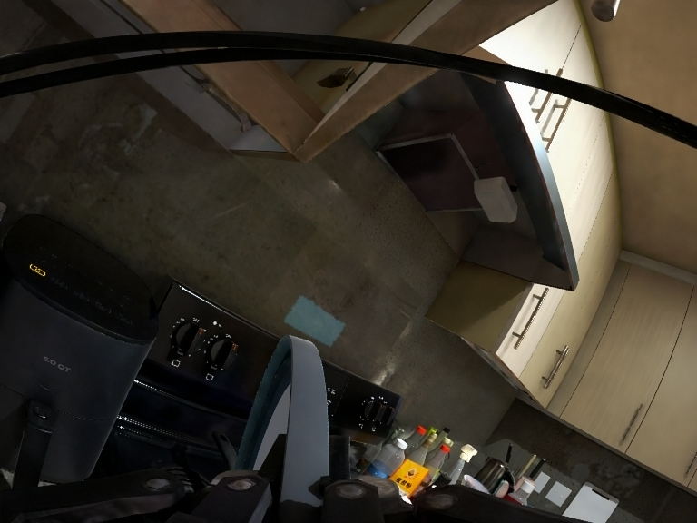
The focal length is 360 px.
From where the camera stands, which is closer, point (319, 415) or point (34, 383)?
point (319, 415)

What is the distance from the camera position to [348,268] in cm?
88.7

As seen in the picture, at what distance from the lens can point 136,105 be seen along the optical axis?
1.655ft

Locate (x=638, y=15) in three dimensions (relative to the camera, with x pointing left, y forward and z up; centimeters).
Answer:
(-87.5, 65.1, 74.1)

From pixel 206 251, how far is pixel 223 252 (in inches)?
1.44

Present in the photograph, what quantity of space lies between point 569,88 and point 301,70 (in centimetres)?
67.7

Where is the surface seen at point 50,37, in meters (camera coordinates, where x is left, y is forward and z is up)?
(0.494, 0.367, 0.371)

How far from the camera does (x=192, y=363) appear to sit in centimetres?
56.4

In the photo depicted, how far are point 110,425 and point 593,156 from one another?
57.73 inches

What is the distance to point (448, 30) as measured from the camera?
12.6 centimetres

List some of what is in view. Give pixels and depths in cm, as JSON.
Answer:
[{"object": "black air fryer", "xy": [53, 355], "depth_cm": 30.0}, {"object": "door", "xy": [620, 402], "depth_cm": 135.5}]

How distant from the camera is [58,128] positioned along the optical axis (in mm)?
433

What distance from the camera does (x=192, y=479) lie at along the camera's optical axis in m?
0.50

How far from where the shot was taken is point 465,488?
63 mm

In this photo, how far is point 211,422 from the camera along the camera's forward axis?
0.64m

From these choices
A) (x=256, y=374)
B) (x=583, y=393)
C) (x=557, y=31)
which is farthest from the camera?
(x=583, y=393)

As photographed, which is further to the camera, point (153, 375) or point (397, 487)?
point (153, 375)

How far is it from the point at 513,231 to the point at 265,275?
76.8 centimetres
